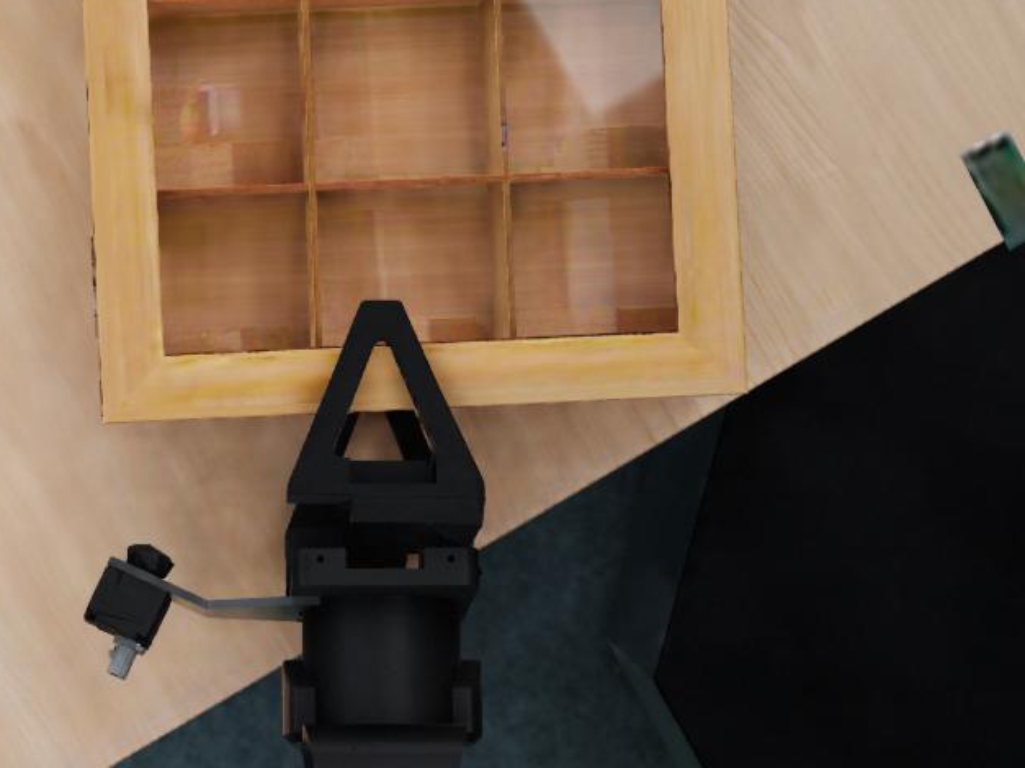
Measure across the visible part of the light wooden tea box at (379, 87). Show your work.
Real size ≈ 22.8 cm
Opposite edges: (87, 101), (730, 71)
Size in pixels = √((730 − 87)² + (101 − 71)²) = 644 px
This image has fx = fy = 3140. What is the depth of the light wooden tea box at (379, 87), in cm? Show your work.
Depth = focal length × real size ÷ size in pixels = 3140 × 22.8 ÷ 644 = 111.2 cm
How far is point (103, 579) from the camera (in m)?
1.12
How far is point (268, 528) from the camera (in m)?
1.22
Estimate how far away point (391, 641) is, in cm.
109.9
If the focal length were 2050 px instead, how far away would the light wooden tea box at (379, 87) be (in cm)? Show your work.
Depth = focal length × real size ÷ size in pixels = 2050 × 22.8 ÷ 644 = 72.6 cm
